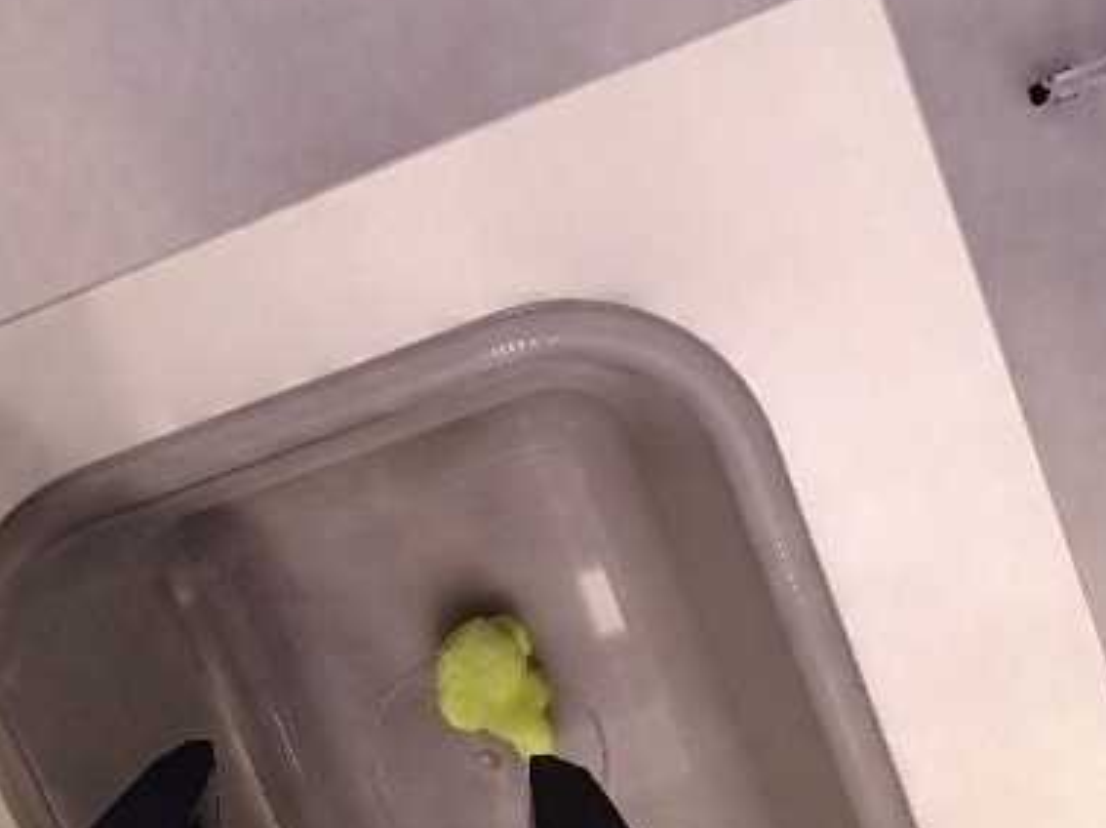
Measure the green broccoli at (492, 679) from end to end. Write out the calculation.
Actual span ≈ 3.1 cm
Endpoints: (486, 620), (498, 736)
Span in the image = sqrt((498 - 486)^2 + (736 - 620)^2) = 117 px
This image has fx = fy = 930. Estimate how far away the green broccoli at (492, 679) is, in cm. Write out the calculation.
Distance from the camera = focal length * actual span / span in the image = 930 * 3.1 / 117 = 24.6 cm
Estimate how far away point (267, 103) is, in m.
0.859
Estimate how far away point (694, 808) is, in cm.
25.7
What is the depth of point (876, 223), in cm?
18.0
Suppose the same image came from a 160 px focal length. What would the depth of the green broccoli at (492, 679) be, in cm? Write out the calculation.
Distance from the camera = focal length * actual span / span in the image = 160 * 3.1 / 117 = 4.2 cm
